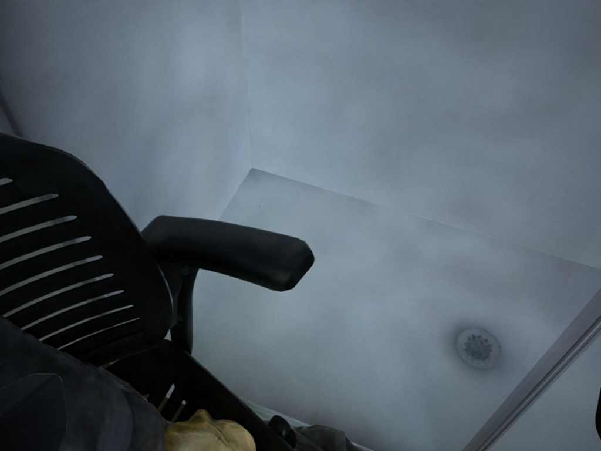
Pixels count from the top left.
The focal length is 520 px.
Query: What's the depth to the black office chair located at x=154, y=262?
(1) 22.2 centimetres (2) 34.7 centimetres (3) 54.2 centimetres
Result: (3)
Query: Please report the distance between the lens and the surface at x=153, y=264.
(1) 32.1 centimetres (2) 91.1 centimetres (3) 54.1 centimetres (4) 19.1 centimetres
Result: (3)
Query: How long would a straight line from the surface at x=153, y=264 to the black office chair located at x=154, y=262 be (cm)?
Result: 0.2 centimetres
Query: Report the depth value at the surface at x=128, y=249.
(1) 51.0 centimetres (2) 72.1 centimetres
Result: (1)
